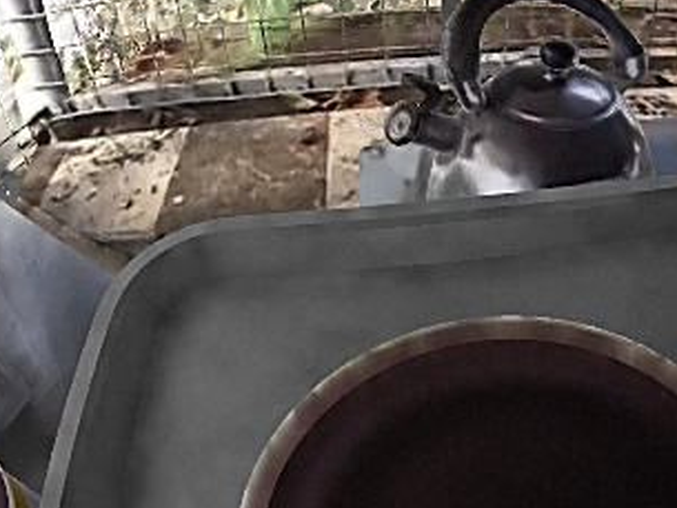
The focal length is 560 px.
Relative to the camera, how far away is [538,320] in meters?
0.086

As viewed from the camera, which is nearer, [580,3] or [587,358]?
[587,358]

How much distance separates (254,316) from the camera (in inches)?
8.71

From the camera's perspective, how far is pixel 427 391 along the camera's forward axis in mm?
84

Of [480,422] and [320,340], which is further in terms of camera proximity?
[320,340]

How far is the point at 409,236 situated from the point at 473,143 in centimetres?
17.2

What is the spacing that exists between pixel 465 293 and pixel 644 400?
0.136 meters

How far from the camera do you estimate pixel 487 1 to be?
12.70 inches

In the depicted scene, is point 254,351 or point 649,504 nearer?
point 649,504

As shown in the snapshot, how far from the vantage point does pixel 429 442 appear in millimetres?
79

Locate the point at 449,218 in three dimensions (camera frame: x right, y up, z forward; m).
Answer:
(0.044, 0.014, 0.218)

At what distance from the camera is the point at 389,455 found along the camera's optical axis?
79mm

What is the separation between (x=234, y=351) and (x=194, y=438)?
38 mm

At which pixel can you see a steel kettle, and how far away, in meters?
(496, 154), 0.351 meters

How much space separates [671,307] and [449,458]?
0.502 ft

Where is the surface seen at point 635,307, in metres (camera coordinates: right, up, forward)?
(0.109, -0.023, 0.189)

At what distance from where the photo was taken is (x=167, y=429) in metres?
0.192

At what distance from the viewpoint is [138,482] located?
0.178 m
